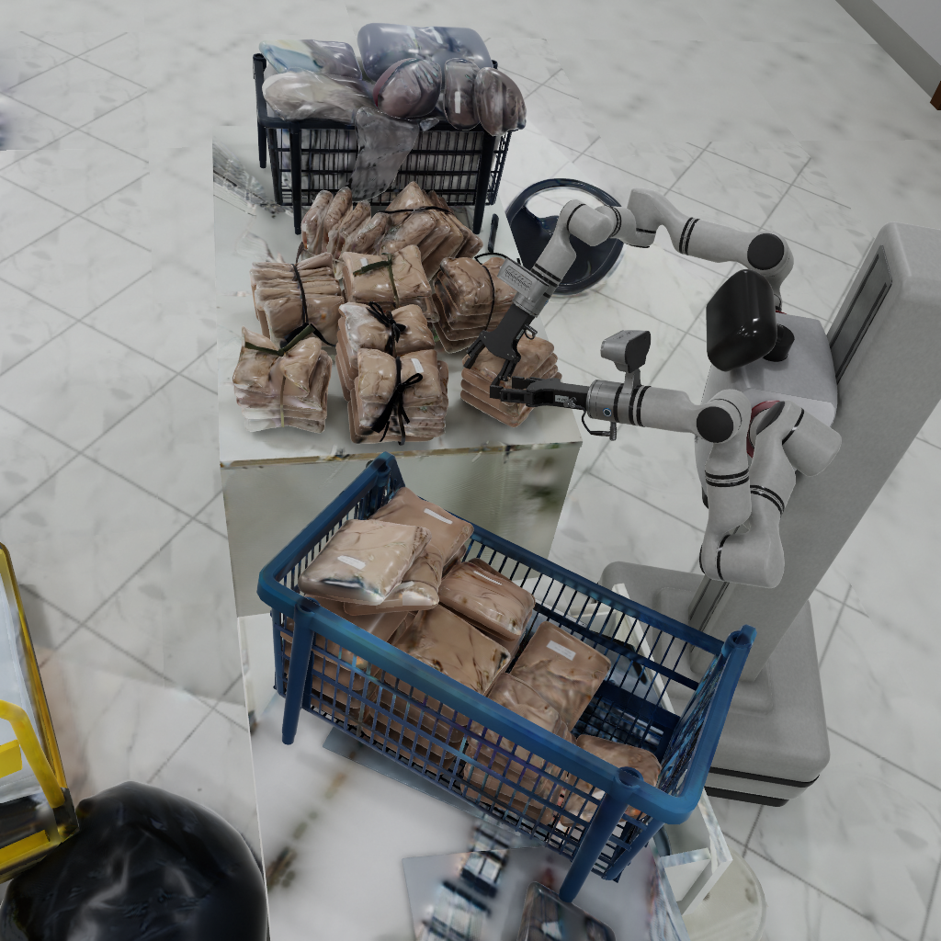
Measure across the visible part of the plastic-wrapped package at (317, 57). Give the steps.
Real span ~ 20.4 cm
Edges: (263, 54), (356, 60)
Apparent span = sqrt((356 - 263)**2 + (60 - 54)**2) = 93 px
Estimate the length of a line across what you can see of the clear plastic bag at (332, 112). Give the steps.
Real span ~ 30.6 cm
Edges: (281, 73), (400, 164)
Apparent span = sqrt((400 - 281)**2 + (164 - 73)**2) = 150 px
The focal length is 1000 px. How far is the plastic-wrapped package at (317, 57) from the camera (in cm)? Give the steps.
Depth = focal length * real span / apparent span = 1000 * 20.4 / 93 = 219.4 cm
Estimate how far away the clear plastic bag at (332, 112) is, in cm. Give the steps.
Depth = focal length * real span / apparent span = 1000 * 30.6 / 150 = 204.0 cm
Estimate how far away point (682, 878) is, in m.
1.420
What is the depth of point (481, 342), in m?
1.867
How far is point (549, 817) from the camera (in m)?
1.256
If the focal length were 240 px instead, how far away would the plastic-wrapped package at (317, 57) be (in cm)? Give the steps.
Depth = focal length * real span / apparent span = 240 * 20.4 / 93 = 52.6 cm
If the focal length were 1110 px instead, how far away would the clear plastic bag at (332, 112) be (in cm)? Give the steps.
Depth = focal length * real span / apparent span = 1110 * 30.6 / 150 = 226.4 cm
